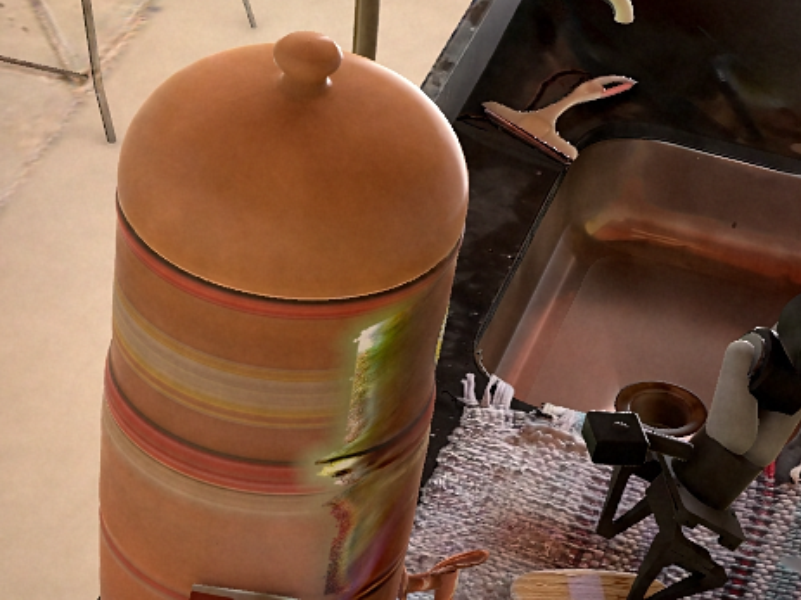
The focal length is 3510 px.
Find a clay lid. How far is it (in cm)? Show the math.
Pixel: (237, 184)
Edges: (117, 165), (466, 165)
Span in pixels = 466 − 117 = 349 px
Real span ≈ 22.8 cm
Depth = focal length × real span ÷ span in pixels = 3510 × 22.8 ÷ 349 = 229.3 cm
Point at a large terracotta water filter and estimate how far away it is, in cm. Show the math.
Pixel: (281, 460)
Edges: (103, 393), (435, 393)
Span in pixels = 435 − 103 = 332 px
Real span ≈ 22.5 cm
Depth = focal length × real span ÷ span in pixels = 3510 × 22.5 ÷ 332 = 237.9 cm
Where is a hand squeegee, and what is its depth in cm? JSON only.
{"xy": [547, 127], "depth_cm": 334.6}
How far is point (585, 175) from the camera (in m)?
3.41
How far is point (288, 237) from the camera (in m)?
2.22
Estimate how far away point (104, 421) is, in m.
2.40
